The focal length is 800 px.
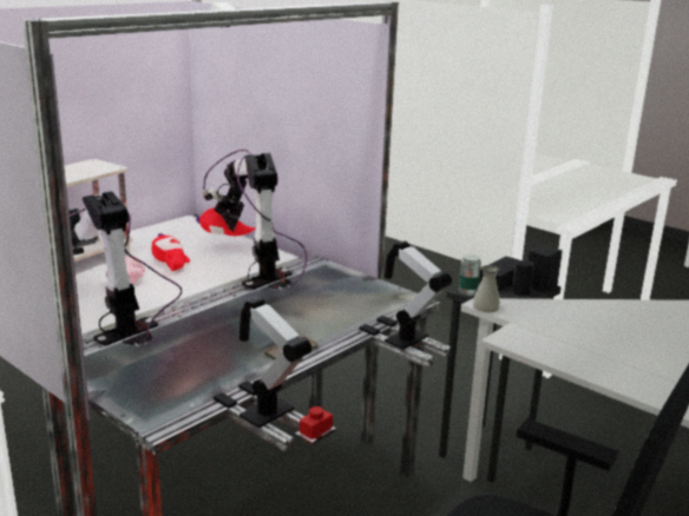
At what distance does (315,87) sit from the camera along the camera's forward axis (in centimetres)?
298.8

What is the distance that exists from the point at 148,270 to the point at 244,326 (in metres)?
1.048

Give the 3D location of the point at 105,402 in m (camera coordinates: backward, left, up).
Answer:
(-2.166, 0.645, -0.390)

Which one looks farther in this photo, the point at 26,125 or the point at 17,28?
the point at 17,28

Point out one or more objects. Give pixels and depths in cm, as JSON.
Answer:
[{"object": "vase", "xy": [487, 298], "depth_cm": 280.6}, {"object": "jar", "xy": [471, 269], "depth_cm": 290.2}, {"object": "red stuffed toy", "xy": [216, 220], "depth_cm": 316.3}]

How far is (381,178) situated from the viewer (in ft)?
9.473

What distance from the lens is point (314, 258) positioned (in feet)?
10.505

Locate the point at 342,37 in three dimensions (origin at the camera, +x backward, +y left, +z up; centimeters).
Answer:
(-283.8, 0.6, 78.2)

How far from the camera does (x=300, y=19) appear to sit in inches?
93.67

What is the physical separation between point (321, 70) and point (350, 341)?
1039mm

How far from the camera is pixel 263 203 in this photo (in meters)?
2.862

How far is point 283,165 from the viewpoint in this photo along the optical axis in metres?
3.213

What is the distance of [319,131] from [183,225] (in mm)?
837

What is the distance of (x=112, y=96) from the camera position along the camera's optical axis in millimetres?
3201

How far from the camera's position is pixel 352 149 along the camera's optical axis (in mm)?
2945

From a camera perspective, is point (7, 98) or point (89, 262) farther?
point (89, 262)

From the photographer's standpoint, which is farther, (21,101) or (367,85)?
(367,85)

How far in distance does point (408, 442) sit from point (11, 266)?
158.6 cm
